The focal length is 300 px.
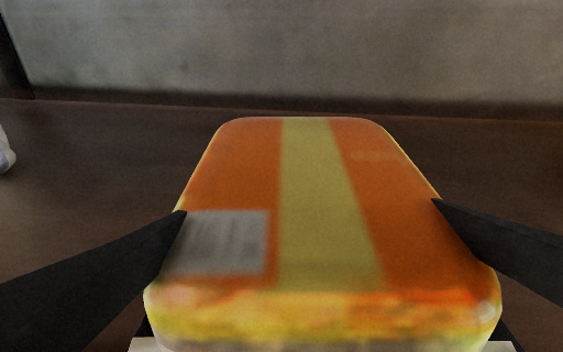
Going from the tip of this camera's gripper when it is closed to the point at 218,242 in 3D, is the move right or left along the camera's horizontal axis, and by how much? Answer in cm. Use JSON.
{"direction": "left", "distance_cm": 2.4}

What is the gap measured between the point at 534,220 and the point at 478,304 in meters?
0.149

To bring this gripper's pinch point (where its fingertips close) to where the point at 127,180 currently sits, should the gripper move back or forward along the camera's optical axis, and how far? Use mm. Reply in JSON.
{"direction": "forward", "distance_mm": 114}

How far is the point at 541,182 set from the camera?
0.203 metres

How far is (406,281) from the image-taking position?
6.3cm

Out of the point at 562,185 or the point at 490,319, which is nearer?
the point at 490,319

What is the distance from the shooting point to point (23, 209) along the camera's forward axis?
181mm

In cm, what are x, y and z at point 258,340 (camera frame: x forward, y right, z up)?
(6.0, -0.5, -3.3)

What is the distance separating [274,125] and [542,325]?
5.26 inches

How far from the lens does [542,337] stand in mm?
110

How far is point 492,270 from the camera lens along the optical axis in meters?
0.068

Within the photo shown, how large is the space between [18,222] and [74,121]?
18.4 centimetres

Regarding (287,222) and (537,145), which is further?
(537,145)

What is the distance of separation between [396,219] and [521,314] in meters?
0.087

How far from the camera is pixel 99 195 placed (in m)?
0.194

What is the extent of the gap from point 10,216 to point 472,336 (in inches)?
9.06

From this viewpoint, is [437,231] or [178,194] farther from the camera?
[178,194]

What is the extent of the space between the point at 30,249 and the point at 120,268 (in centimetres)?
14.4

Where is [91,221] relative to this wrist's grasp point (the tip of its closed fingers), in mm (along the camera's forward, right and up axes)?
(75, -118, -12)

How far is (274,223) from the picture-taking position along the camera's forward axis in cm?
7.8

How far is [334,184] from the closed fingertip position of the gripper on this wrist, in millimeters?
14

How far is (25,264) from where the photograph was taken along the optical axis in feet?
0.468

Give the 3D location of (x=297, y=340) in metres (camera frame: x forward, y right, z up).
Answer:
(0.060, 0.003, -0.033)

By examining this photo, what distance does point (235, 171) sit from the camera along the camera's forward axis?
10.2 cm

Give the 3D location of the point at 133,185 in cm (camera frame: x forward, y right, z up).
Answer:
(20.4, -10.2, -0.6)

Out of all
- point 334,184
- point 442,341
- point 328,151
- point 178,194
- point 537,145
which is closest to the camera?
point 442,341

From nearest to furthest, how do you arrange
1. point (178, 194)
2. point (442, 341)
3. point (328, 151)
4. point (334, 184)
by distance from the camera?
point (442, 341)
point (334, 184)
point (328, 151)
point (178, 194)
